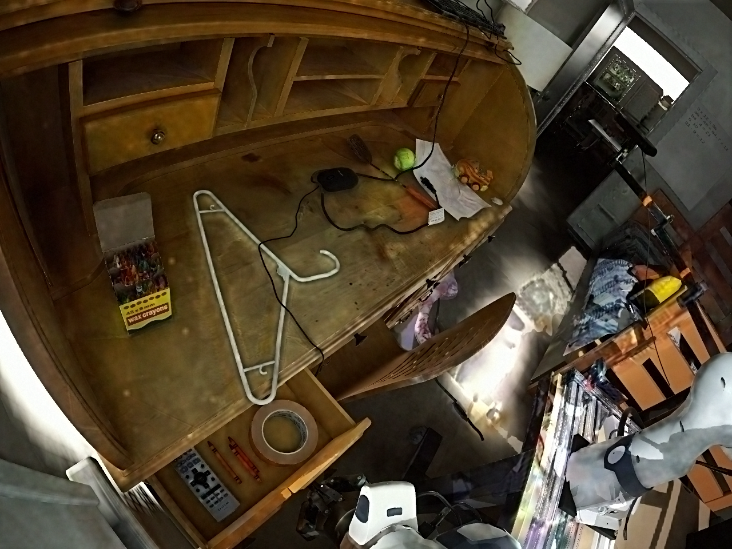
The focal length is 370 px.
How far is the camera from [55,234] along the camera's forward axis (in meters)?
0.44

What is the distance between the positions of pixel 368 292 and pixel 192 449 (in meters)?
0.42

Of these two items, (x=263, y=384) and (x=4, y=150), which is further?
(x=263, y=384)

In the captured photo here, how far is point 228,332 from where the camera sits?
0.50 meters

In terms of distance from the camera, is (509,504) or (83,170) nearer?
(83,170)

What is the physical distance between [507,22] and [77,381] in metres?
1.48

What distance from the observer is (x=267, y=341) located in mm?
529

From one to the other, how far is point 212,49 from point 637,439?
2.964 feet

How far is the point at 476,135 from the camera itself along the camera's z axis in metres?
1.11

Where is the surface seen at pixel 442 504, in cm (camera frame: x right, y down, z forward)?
(19.2, 57.4, 77.4)

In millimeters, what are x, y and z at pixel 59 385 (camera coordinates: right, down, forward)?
(-246, 89, 211)

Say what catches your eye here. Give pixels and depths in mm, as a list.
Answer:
- small desk drawer [100, 136]: 349 mm
- white plastic hanger [229, 330]: 505 mm

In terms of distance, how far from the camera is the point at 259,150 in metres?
0.78

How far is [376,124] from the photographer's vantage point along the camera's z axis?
106.5 cm

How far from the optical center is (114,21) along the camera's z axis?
0.23m

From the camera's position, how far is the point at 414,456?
45.28 inches

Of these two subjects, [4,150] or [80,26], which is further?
[4,150]

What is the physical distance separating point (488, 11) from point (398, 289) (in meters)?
1.23
